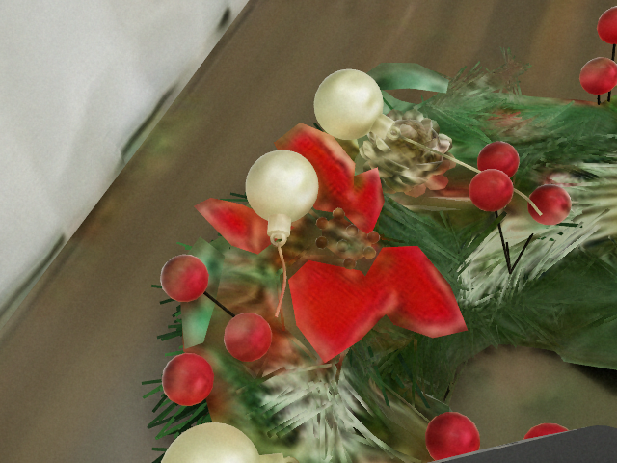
Tell me how far into the scene the berry at (487, 182) sits, measured from the camera. Give it in centimetres. Return JSON.
Answer: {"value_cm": 19.2}
Tell me how far into the scene the green ribbon at (412, 77) sits, measured from the camera. Give it in centimetres. Return JSON.
Answer: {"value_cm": 22.3}
Tell me how far into the scene the red flower at (333, 290) sits, measured from the camera. Give it in centimetres. Return JSON.
Answer: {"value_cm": 18.2}
